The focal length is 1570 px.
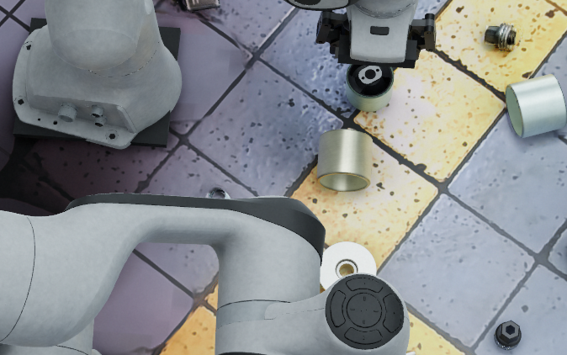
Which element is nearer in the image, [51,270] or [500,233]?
[51,270]

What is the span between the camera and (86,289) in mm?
1315

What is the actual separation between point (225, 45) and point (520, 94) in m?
0.40

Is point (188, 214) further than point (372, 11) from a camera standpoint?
No

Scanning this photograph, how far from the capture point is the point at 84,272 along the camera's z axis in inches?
51.81

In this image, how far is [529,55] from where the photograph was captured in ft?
6.90

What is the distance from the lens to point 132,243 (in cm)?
137.0

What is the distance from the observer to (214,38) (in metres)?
2.12

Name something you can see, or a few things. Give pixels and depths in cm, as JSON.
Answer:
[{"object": "large silver sleeve", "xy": [535, 106], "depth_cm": 200.1}, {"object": "black hex fitting", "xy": [503, 344], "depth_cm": 194.3}, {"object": "metal sleeve", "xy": [339, 174], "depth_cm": 204.3}]

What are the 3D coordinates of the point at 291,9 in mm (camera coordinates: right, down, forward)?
(11, -228, 2135)

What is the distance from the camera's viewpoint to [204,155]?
6.763 feet

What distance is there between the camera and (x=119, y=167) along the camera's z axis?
205.7 centimetres

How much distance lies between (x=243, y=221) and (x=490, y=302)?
0.63 meters

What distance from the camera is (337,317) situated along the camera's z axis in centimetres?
137.9

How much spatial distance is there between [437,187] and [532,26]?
0.27m

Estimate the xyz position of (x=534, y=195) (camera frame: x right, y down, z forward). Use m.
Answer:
(0.325, 0.023, 2.032)

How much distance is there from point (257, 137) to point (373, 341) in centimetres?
72.8
